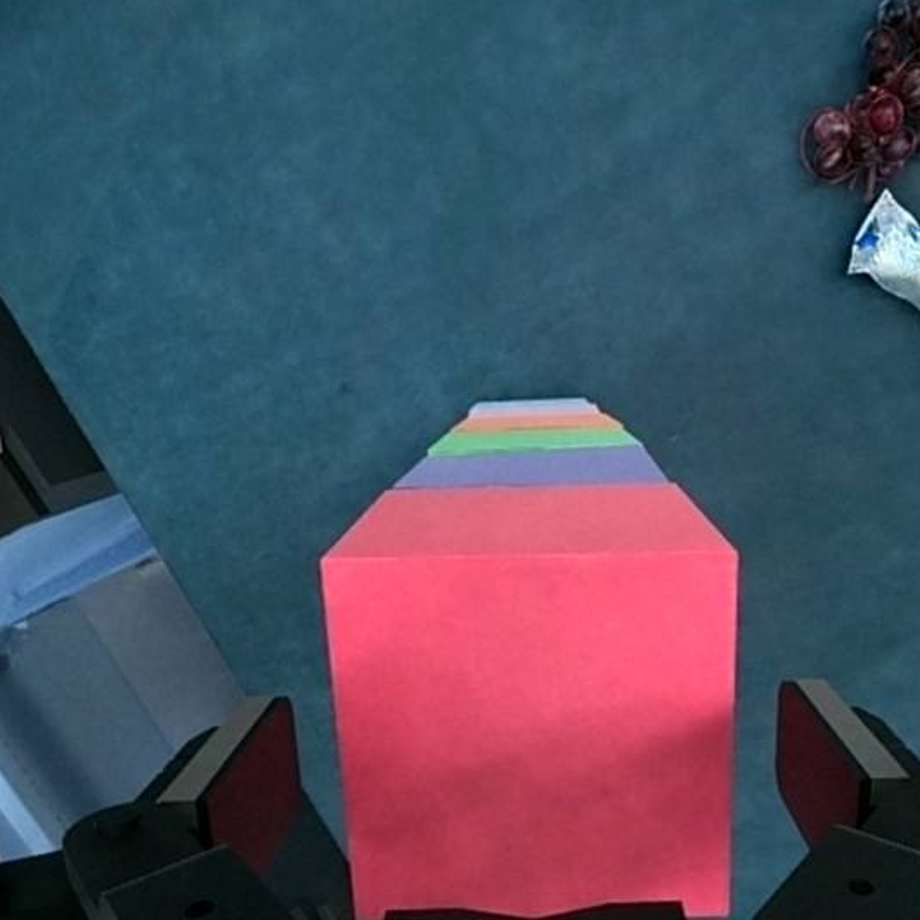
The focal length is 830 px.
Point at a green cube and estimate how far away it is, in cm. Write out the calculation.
Location: (602, 437)
Opposite edges: (434, 444), (634, 437)
Size in the image = √((634 - 434)² + (444 - 437)²) = 200 px
Real size ≈ 7.0 cm
Depth = focal length × real size / size in the image = 830 × 7.0 / 200 = 29.1 cm
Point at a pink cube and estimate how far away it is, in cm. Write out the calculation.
Location: (563, 657)
Opposite edges: (334, 704), (734, 699)
Size in the image = √((734 - 334)² + (704 - 699)²) = 400 px
Real size ≈ 7.0 cm
Depth = focal length × real size / size in the image = 830 × 7.0 / 400 = 14.5 cm
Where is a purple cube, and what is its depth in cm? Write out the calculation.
Location: (458, 468)
Opposite edges: (407, 473), (654, 463)
Size in the image = √((654 - 407)² + (473 - 463)²) = 247 px
Real size ≈ 7.0 cm
Depth = focal length × real size / size in the image = 830 × 7.0 / 247 = 23.5 cm
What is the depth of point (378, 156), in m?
0.499
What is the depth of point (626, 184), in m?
0.505
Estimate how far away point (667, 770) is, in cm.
14.8
